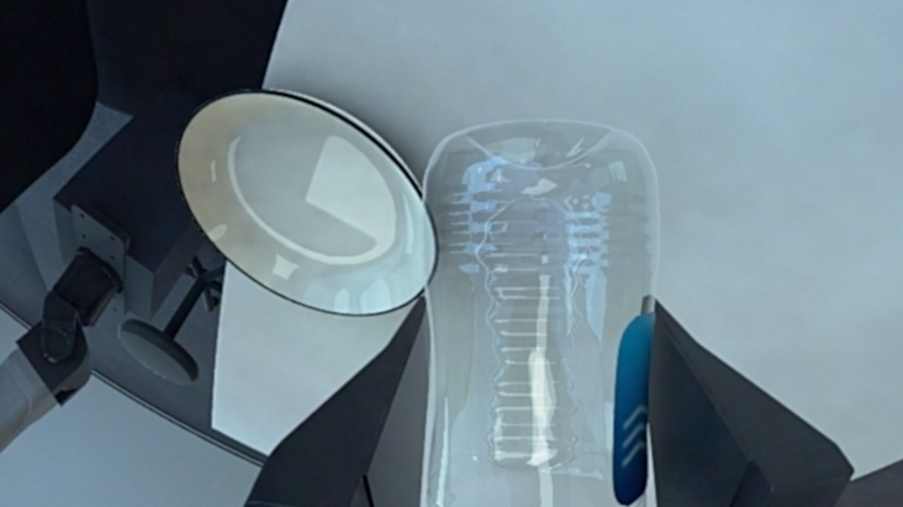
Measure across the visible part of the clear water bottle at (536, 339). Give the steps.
True span ≈ 5.4 cm
Endpoints: (432, 339), (652, 339)
Span in pixels = 652 - 432 = 220 px
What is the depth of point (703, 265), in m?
0.303
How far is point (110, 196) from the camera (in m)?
0.411
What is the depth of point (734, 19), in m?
0.194
